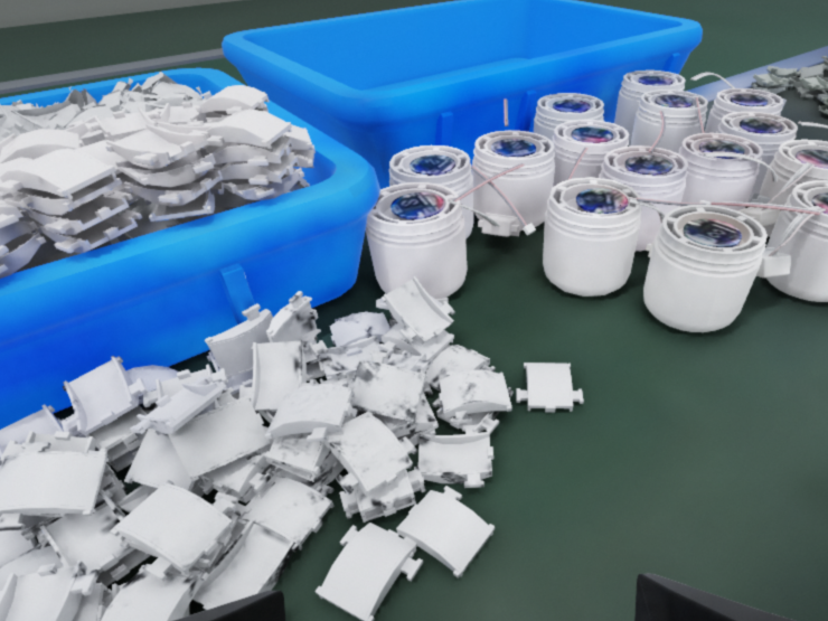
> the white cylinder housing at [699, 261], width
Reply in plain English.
Something like 5.2cm.
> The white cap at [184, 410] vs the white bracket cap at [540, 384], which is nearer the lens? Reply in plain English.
The white cap.
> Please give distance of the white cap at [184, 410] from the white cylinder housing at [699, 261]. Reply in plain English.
23.4cm or so.
